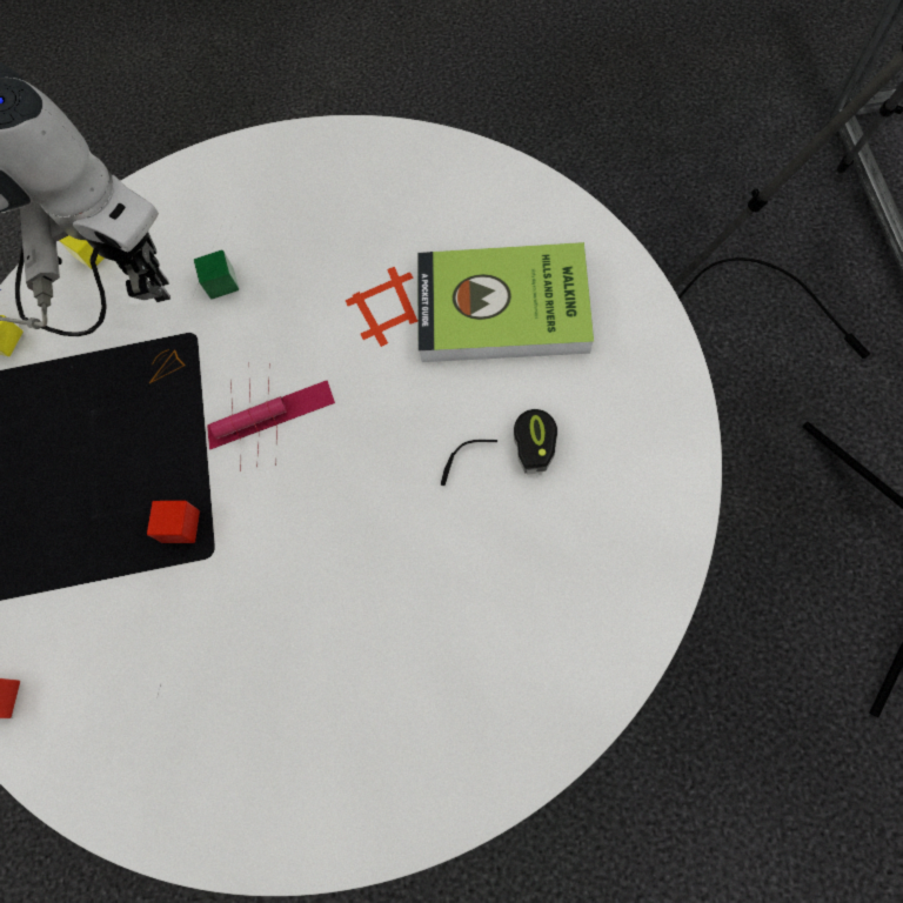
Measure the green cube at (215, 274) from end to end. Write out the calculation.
Physical size ≈ 5.9 cm
Opposite edges: (198, 280), (233, 268)
Apparent size = √((233 − 198)² + (280 − 268)²) = 37 px
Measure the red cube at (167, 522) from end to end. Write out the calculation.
Physical size ≈ 6.3 cm
Opposite edges: (149, 522), (197, 522)
Apparent size = 197 − 149 = 48 px
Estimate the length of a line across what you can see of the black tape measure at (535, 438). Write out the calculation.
Physical size ≈ 9.3 cm
Opposite edges: (535, 409), (535, 473)
Apparent size = 473 − 409 = 64 px
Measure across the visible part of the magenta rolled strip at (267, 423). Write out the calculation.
Physical size ≈ 19.6 cm
Opposite edges: (209, 445), (333, 400)
Apparent size = √((333 − 209)² + (445 − 400)²) = 132 px
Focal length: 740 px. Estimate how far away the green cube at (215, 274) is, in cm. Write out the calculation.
Depth = focal length × physical size ÷ apparent size = 740 × 5.9 ÷ 37 = 118.0 cm
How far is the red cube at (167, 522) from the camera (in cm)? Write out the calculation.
Depth = focal length × physical size ÷ apparent size = 740 × 6.3 ÷ 48 = 97.1 cm
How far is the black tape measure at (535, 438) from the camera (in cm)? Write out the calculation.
Depth = focal length × physical size ÷ apparent size = 740 × 9.3 ÷ 64 = 107.5 cm
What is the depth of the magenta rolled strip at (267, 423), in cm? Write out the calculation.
Depth = focal length × physical size ÷ apparent size = 740 × 19.6 ÷ 132 = 109.9 cm
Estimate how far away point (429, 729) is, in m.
0.93
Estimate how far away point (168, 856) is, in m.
0.90
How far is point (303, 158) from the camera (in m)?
1.27
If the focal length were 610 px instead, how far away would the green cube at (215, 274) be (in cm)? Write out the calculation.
Depth = focal length × physical size ÷ apparent size = 610 × 5.9 ÷ 37 = 97.3 cm
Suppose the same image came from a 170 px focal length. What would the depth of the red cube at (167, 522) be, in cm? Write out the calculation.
Depth = focal length × physical size ÷ apparent size = 170 × 6.3 ÷ 48 = 22.3 cm
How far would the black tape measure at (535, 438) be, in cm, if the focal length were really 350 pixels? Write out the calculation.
Depth = focal length × physical size ÷ apparent size = 350 × 9.3 ÷ 64 = 50.9 cm
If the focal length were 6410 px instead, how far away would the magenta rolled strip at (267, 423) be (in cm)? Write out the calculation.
Depth = focal length × physical size ÷ apparent size = 6410 × 19.6 ÷ 132 = 951.8 cm
